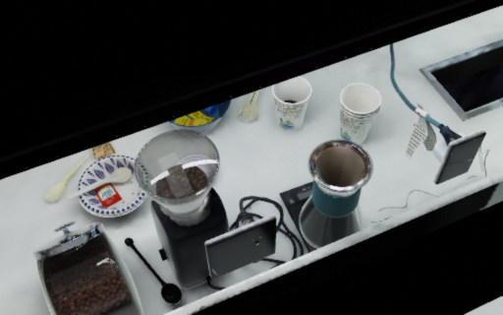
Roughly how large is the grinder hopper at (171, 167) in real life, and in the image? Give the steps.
True size ≈ 13.6 cm
Edge pixels: (139, 184), (215, 145)
Size in the image = sqrt((215 - 139)^2 + (184 - 145)^2) = 85 px
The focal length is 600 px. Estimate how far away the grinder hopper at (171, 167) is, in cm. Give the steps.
Distance from the camera = focal length * true size / size in the image = 600 * 13.6 / 85 = 96.0 cm
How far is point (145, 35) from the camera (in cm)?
54.2
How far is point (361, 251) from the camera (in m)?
1.162
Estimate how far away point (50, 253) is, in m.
1.016
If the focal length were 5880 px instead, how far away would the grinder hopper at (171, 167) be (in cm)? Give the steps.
Distance from the camera = focal length * true size / size in the image = 5880 * 13.6 / 85 = 940.8 cm
